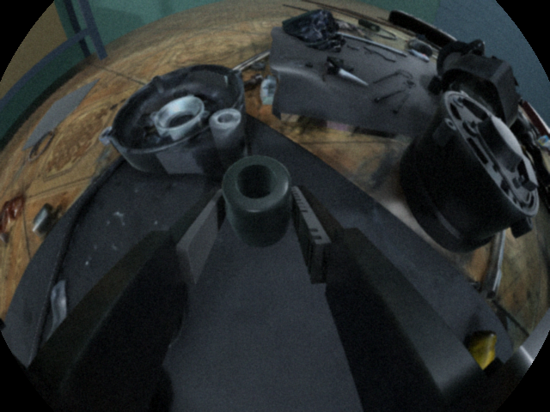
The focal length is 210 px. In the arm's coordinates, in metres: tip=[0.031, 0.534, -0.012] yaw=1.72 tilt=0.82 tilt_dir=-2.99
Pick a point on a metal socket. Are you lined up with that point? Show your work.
Metal socket: pixel (50, 215)
Where the gripper would land if it went straight down: (262, 234)
Gap right in the image ≈ -0.240 m
Gap up in the image ≈ 0.014 m
Image right, in the arm's axes = (cos(yaw), sin(yaw)) = (cos(1.72), sin(1.72)) = (-0.149, 0.989)
Image up, in the arm's axes = (-sin(yaw), cos(yaw)) = (-0.989, -0.149)
Move = gap right × image right + gap up × image up = -0.240 × (-0.149, 0.989) + 0.014 × (-0.989, -0.149) = (0.022, -0.239) m
New position = tip + move = (0.031, 0.534) + (0.022, -0.239) = (0.053, 0.295) m
Distance to move = √(0.022² + (-0.239)²) = 0.240 m
Lined up (within 0.02 m)? 0.240 ≥ 0.02, so no
